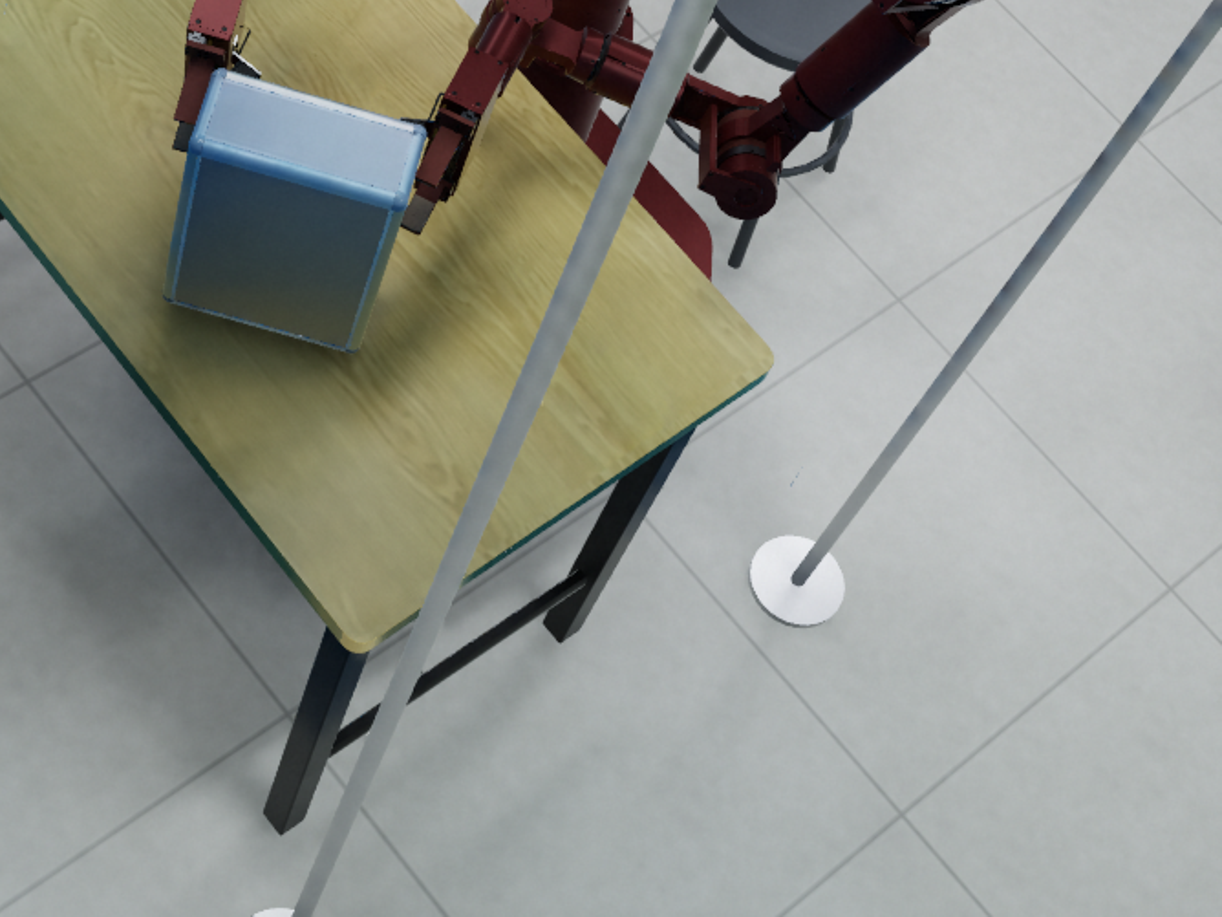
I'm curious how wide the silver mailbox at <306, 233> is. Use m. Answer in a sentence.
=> My estimate is 0.21 metres.
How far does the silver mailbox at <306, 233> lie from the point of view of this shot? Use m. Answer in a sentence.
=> Its depth is about 2.18 metres.
